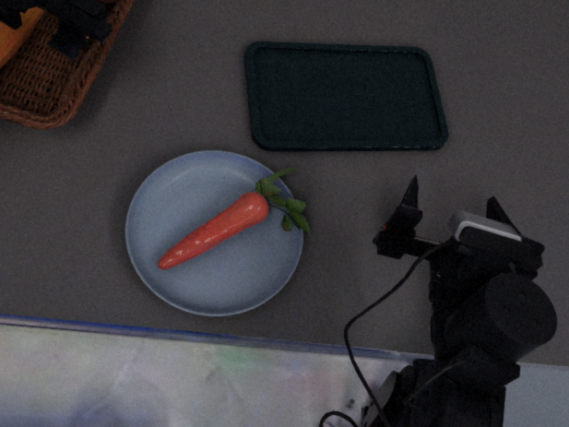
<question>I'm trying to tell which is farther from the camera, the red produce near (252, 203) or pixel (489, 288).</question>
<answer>The red produce near (252, 203)</answer>
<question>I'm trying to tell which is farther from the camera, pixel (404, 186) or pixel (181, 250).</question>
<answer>Pixel (404, 186)</answer>
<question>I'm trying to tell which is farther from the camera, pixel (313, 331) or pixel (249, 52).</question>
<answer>Pixel (249, 52)</answer>
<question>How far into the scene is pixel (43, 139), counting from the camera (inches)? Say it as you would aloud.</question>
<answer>Twenty-seven inches</answer>
